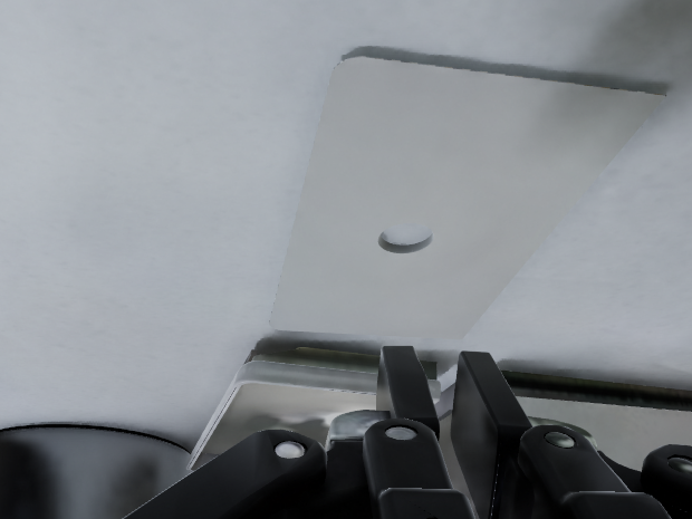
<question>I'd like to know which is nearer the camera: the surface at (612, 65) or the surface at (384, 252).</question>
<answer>Should be the surface at (612, 65).</answer>
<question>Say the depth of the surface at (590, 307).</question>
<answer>About 32.9 cm.</answer>
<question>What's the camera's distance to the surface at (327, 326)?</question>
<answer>About 33.5 cm.</answer>
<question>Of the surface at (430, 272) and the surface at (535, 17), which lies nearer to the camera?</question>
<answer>It's the surface at (535, 17).</answer>
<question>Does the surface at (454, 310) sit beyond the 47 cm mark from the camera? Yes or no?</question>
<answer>no</answer>
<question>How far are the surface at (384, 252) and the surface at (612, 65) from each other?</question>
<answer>About 10.8 cm.</answer>
